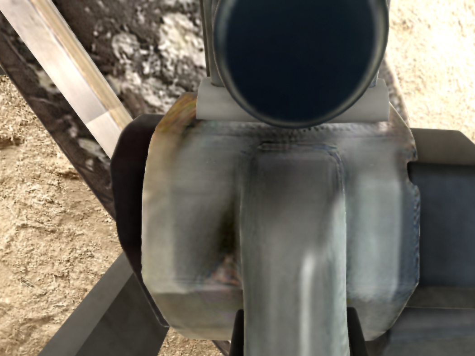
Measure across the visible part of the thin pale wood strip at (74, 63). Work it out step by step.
True size ≈ 3.3 cm
Edge pixels: (52, 80), (88, 54)
Size in the image = √((88 − 52)² + (80 − 54)²) = 44 px
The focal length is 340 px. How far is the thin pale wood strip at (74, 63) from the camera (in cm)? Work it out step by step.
Depth = focal length × true size / size in the image = 340 × 3.3 / 44 = 25.5 cm
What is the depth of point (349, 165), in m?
0.122
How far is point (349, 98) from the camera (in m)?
0.080
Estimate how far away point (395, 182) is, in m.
0.119
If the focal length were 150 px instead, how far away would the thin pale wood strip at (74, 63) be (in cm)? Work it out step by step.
Depth = focal length × true size / size in the image = 150 × 3.3 / 44 = 11.2 cm
